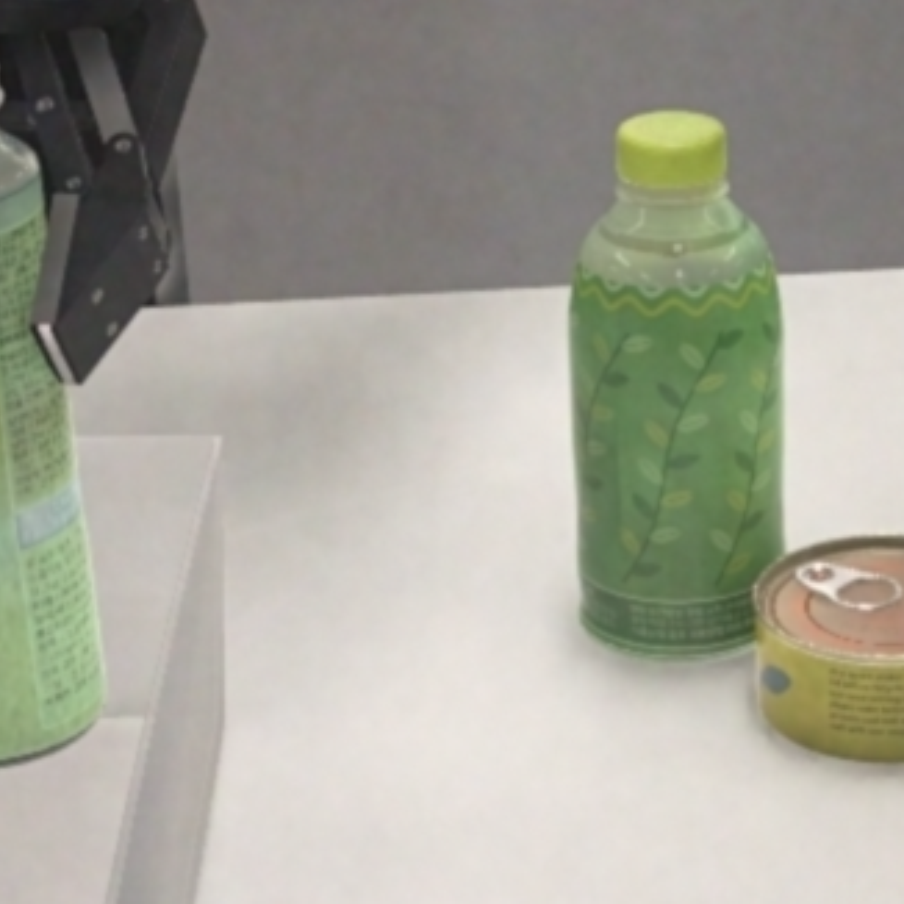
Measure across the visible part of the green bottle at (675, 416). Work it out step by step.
Real span ~ 13.7 cm
Edges: (673, 189), (679, 665)
Span in the image = sqrt((679 - 673)**2 + (665 - 189)**2) = 476 px
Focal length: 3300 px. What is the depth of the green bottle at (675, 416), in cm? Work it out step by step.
Distance = focal length * real span / span in the image = 3300 * 13.7 / 476 = 95.0 cm
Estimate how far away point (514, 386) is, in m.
1.12
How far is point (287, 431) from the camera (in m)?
1.09
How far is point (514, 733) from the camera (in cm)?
91.0
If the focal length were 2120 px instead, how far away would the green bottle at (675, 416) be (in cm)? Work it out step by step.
Distance = focal length * real span / span in the image = 2120 * 13.7 / 476 = 61.0 cm
